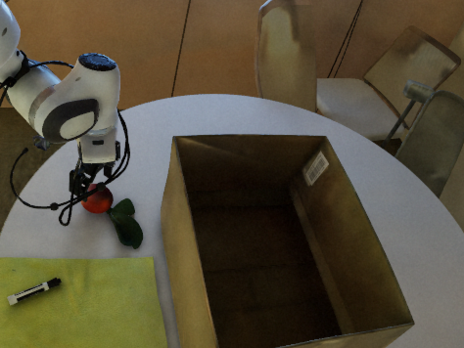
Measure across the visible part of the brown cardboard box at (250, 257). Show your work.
Actual size ~ 42.7 cm
Edge pixels: (168, 271), (377, 236)
Size in pixels = sqrt((377 - 168)**2 + (271 - 236)**2) = 212 px
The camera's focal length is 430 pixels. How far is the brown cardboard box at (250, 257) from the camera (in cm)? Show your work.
Distance from the camera = focal length * actual size / size in pixels = 430 * 42.7 / 212 = 86.6 cm
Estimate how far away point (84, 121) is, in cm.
69.2
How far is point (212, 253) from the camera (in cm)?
98.4
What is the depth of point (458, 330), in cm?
99.3
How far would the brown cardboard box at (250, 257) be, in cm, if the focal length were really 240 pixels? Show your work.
Distance from the camera = focal length * actual size / size in pixels = 240 * 42.7 / 212 = 48.3 cm
